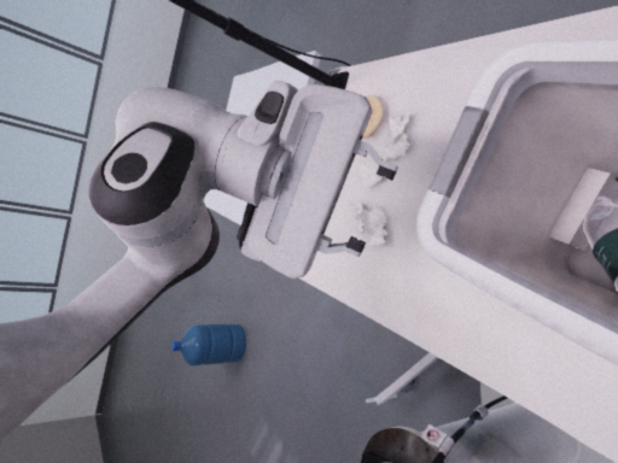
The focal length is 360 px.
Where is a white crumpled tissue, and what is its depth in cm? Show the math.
Position in the image: (369, 218)
Edges: (355, 225), (385, 219)
Span in pixels = √((385 - 355)² + (225 - 219)²) = 31 px
Real span ≈ 7.3 cm
Depth = focal length × real span / span in pixels = 360 × 7.3 / 31 = 84.8 cm
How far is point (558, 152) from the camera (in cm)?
39.9
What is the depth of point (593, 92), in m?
0.300
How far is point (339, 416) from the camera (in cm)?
181.7
